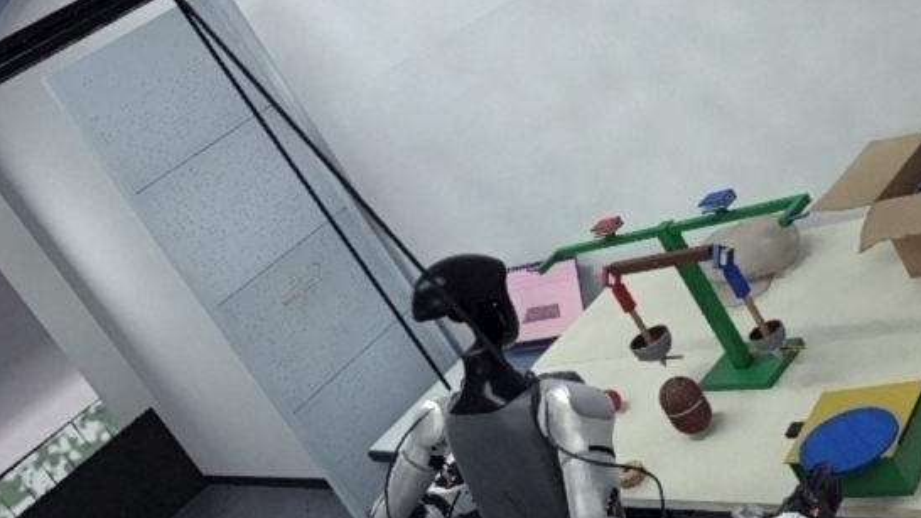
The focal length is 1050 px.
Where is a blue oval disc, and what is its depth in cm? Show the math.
Position in the image: (866, 431)
Edge pixels: (801, 464), (895, 417)
Size in pixels = √((895 − 801)² + (464 − 417)²) = 105 px
Real size ≈ 12.9 cm
Distance = focal length × real size / size in pixels = 1050 × 12.9 / 105 = 129.0 cm
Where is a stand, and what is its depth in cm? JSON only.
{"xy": [729, 366], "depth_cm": 180.5}
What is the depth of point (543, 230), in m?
2.771
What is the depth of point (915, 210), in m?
1.604
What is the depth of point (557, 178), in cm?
261.6
